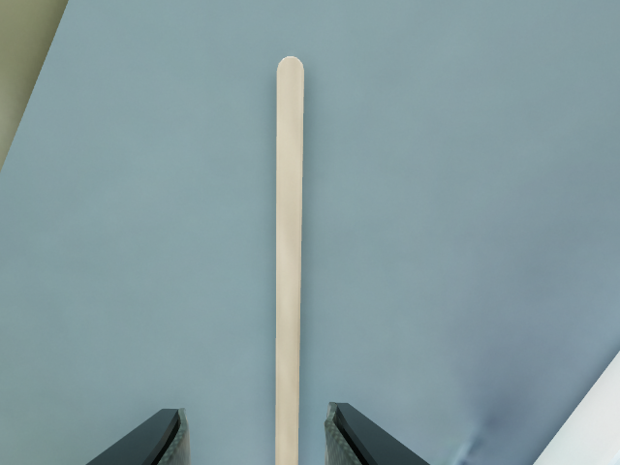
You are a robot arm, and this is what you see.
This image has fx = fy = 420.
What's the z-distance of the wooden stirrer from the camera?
9.5 cm
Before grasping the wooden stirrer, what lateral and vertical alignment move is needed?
right 0.6 cm; up 4.9 cm
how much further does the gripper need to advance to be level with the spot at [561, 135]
3.4 cm
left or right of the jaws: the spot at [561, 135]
right
